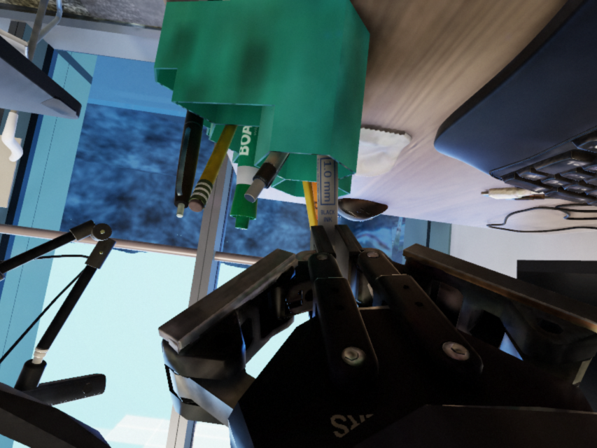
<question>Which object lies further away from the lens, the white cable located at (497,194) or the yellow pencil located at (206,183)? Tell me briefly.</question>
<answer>The more distant is the white cable.</answer>
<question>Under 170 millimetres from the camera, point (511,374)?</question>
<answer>yes</answer>
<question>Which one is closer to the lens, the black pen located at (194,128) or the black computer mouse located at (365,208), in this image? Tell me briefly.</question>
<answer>The black pen, by the look of it.</answer>
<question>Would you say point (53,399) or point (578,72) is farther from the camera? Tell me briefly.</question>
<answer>point (53,399)</answer>
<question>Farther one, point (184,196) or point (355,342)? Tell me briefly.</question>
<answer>That would be point (184,196).</answer>
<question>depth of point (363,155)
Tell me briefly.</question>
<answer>Roughly 346 millimetres from the viewpoint.</answer>
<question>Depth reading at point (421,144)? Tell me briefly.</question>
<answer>327 millimetres or so.</answer>
